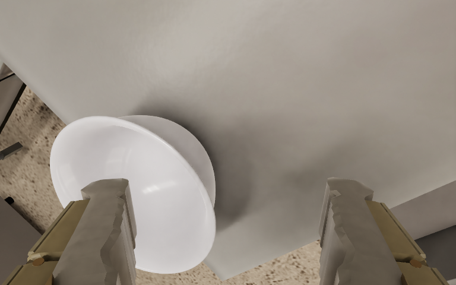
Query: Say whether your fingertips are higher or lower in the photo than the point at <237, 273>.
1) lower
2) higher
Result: 2)
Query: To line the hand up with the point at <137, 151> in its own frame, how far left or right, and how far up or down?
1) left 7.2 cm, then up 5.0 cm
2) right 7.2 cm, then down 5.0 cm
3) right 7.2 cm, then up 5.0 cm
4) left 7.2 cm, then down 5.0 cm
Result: 4)
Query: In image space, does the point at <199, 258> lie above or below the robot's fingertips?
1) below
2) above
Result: 1)
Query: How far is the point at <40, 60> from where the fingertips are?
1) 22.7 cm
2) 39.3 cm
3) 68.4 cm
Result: 1)
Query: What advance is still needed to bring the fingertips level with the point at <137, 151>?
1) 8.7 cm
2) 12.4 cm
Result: 2)
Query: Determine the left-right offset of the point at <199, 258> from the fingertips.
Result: left 1.9 cm
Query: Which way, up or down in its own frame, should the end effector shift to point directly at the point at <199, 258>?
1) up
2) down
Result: 2)
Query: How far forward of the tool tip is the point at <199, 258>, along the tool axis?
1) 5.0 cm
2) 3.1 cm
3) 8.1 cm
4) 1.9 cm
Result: 1)
